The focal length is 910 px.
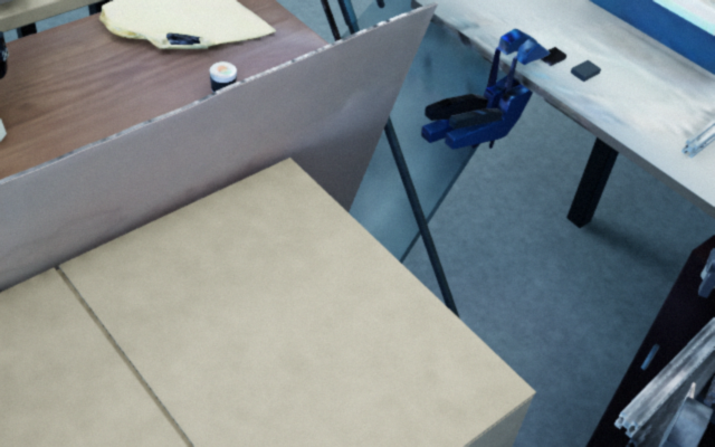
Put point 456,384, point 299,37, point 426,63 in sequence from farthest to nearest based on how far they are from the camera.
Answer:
point 426,63 → point 299,37 → point 456,384

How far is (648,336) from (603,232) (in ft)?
2.73

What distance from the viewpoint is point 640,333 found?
177.3 cm

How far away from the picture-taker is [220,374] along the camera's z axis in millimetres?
808

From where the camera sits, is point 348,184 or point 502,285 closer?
point 348,184

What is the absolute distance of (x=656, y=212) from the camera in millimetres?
2013

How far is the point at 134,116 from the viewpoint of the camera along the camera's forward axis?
3.395ft

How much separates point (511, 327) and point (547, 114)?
681 millimetres

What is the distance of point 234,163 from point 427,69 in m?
0.43

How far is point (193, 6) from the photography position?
1.17 m

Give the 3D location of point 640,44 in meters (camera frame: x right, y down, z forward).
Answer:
(0.371, -0.235, 1.187)

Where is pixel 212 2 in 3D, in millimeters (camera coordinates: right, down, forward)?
(-189, -288, 1184)

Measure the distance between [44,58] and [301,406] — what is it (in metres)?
0.57

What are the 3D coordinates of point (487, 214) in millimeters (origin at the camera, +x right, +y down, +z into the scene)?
(281, -21, 1961)

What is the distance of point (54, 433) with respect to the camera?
0.75 metres

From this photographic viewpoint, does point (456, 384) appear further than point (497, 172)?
No

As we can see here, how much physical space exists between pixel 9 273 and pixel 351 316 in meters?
0.32

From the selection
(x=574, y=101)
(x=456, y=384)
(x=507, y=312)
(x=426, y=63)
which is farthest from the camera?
(x=507, y=312)

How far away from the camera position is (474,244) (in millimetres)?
1896

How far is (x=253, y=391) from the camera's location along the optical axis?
79.9 cm

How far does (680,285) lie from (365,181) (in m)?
0.52

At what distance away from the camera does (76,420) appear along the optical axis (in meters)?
0.76

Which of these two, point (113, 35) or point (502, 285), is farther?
point (502, 285)
